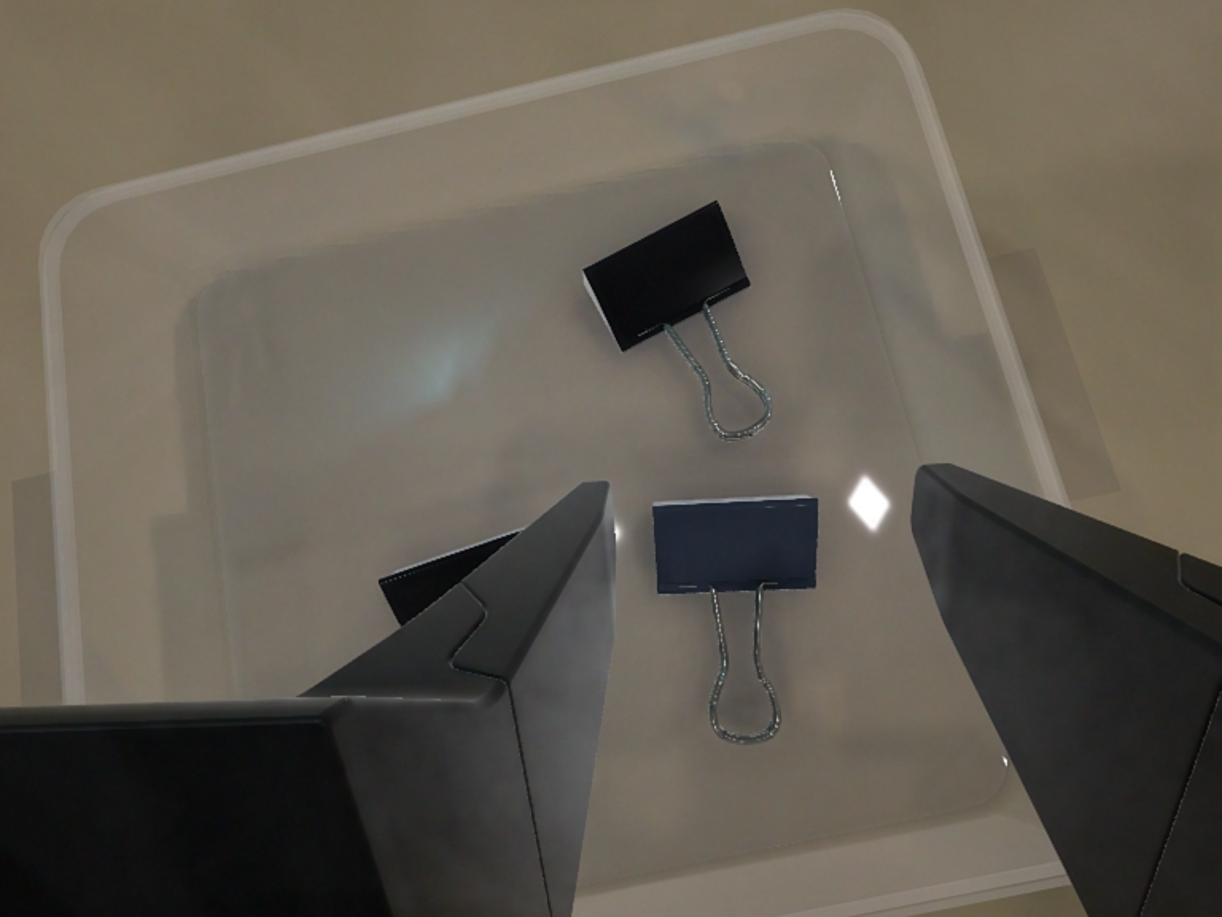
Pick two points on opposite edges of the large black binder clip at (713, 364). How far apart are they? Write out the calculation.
Physical size ≈ 4.7 cm
Endpoints: (647, 235), (750, 436)
Apparent size = sqrt((750 - 647)^2 + (436 - 235)^2) = 226 px
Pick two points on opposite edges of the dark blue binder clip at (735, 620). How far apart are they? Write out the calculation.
Physical size ≈ 4.8 cm
Endpoints: (735, 498), (735, 744)
Apparent size = 744 - 498 = 246 px
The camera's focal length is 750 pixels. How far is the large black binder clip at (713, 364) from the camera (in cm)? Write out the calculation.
Depth = focal length * physical size / apparent size = 750 * 4.7 / 226 = 15.6 cm
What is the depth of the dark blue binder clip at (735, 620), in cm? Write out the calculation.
Depth = focal length * physical size / apparent size = 750 * 4.8 / 246 = 14.6 cm
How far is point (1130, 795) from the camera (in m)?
0.064
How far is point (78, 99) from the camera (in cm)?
19.6
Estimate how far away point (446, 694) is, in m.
0.054
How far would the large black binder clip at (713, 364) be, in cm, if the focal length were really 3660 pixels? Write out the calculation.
Depth = focal length * physical size / apparent size = 3660 * 4.7 / 226 = 76.1 cm
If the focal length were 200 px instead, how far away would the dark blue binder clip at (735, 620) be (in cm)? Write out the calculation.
Depth = focal length * physical size / apparent size = 200 * 4.8 / 246 = 3.9 cm
